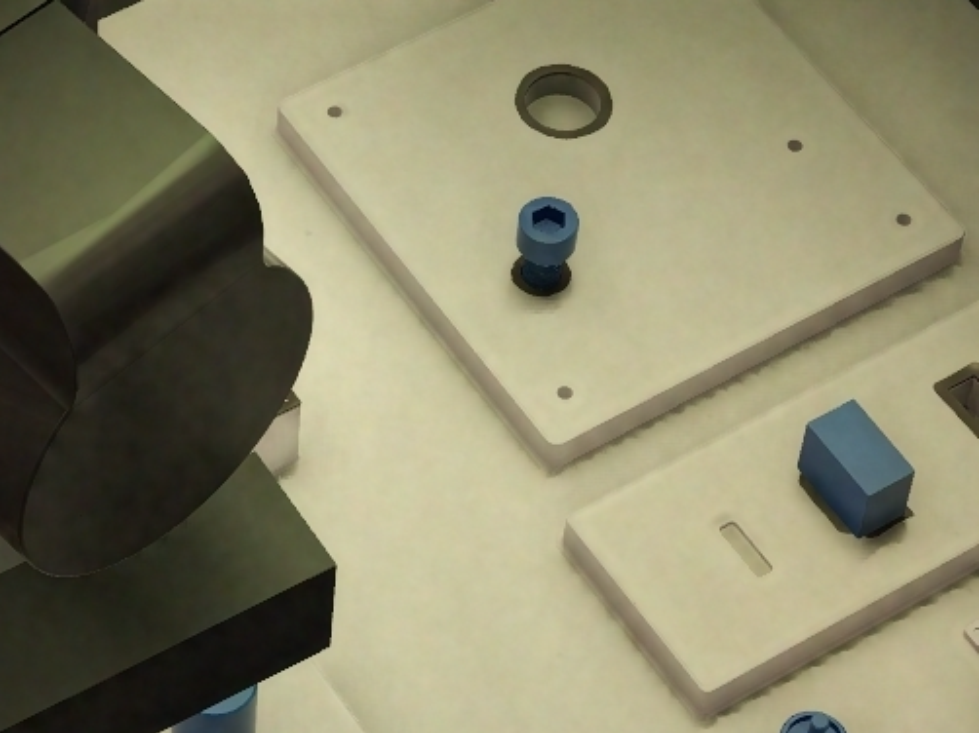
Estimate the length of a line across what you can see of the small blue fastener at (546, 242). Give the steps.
Real span: about 1.3 cm
Opposite edges: (515, 239), (575, 246)
Span in the image = sqrt((575 - 515)^2 + (246 - 239)^2) = 60 px
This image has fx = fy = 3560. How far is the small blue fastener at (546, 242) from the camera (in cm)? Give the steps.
Distance from the camera = focal length * real span / span in the image = 3560 * 1.3 / 60 = 77.1 cm
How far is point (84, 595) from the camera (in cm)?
55.6
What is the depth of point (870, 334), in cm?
77.4
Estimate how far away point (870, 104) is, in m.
0.811
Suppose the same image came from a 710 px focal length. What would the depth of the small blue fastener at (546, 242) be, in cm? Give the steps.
Distance from the camera = focal length * real span / span in the image = 710 * 1.3 / 60 = 15.4 cm
